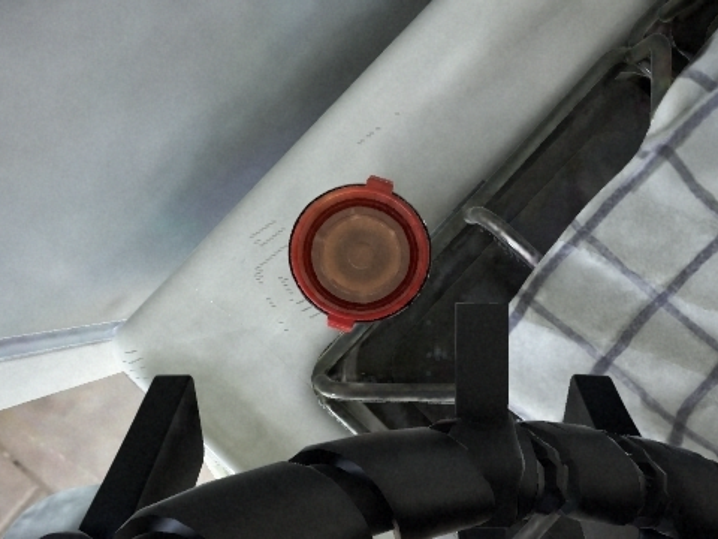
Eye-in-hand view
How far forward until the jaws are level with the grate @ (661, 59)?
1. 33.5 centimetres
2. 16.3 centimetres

2.

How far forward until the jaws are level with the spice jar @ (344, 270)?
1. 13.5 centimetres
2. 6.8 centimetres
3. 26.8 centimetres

2.

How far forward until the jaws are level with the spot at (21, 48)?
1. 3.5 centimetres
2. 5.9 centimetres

2.

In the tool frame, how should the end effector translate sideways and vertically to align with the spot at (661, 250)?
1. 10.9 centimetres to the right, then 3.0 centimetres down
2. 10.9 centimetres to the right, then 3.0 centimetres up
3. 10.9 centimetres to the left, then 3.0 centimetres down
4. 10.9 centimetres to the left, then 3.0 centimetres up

1.

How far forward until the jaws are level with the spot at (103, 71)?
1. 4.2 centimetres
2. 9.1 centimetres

2.

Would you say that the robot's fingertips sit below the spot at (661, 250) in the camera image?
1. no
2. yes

2.

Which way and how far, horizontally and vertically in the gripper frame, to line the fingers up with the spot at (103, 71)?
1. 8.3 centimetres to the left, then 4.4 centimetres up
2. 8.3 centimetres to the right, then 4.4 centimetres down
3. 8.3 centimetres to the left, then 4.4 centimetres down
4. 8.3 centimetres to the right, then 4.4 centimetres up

1.

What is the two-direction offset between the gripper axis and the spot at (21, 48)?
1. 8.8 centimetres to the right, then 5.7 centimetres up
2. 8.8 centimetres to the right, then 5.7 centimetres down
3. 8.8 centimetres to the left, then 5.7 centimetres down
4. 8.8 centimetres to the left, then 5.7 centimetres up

4.

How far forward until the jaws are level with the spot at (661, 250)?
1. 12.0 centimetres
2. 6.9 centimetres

1.

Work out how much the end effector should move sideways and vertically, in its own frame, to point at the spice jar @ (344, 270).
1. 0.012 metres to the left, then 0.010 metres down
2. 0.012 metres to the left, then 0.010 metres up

1.

